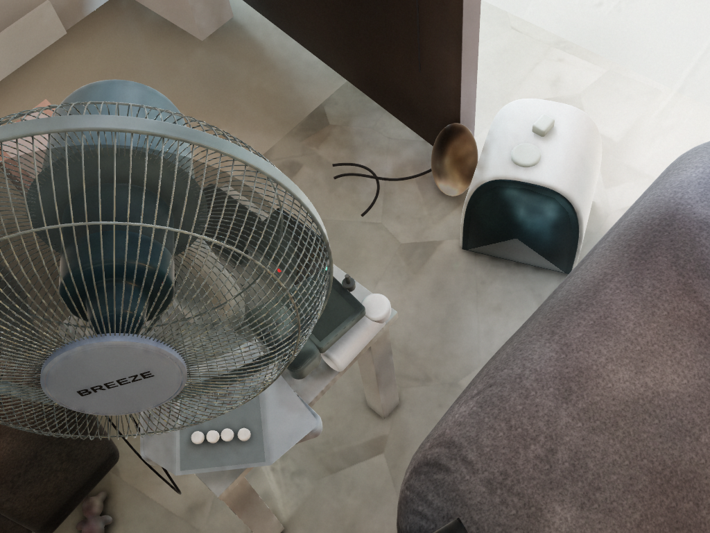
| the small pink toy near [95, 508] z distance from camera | 1.25 metres. |
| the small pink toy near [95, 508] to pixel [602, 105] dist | 1.29 metres. |
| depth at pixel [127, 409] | 0.58 metres. |
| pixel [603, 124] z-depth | 1.61 metres. |
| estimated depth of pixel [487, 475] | 0.66 metres. |
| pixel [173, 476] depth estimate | 1.29 metres. |
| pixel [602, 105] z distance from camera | 1.63 metres. |
